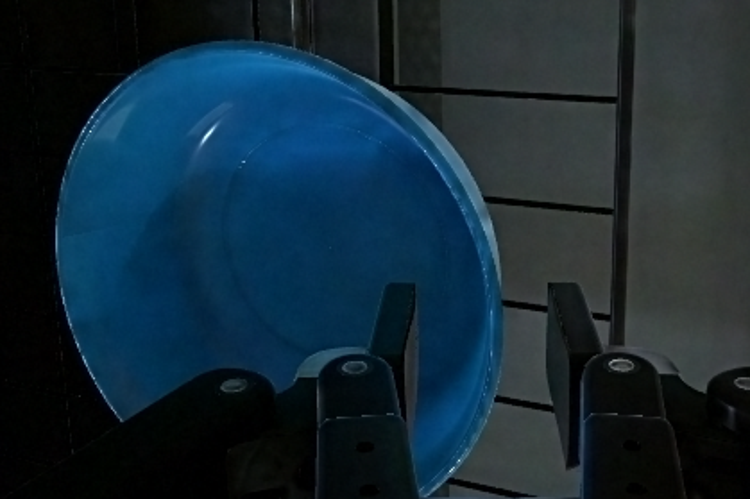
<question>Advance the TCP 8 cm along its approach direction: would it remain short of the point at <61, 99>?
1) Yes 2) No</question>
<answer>1</answer>
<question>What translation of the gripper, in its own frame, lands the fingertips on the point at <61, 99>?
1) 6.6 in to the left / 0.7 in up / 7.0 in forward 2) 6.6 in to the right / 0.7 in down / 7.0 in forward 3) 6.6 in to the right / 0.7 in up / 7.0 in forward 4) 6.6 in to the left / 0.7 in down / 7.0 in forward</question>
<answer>1</answer>
